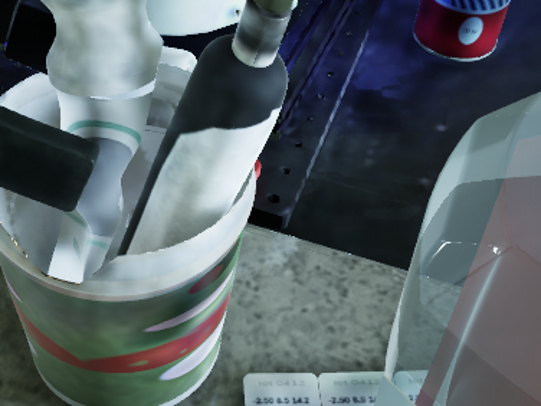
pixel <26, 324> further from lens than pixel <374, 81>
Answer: No
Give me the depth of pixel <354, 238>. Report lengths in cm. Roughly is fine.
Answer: 55 cm
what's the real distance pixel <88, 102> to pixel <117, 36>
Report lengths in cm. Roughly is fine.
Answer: 2 cm
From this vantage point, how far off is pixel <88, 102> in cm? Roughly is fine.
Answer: 24 cm
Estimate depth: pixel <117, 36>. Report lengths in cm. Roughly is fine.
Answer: 23 cm
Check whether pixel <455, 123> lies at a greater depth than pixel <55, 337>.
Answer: Yes
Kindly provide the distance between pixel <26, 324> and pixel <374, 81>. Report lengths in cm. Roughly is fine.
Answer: 40 cm
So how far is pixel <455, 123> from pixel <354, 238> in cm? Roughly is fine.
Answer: 13 cm
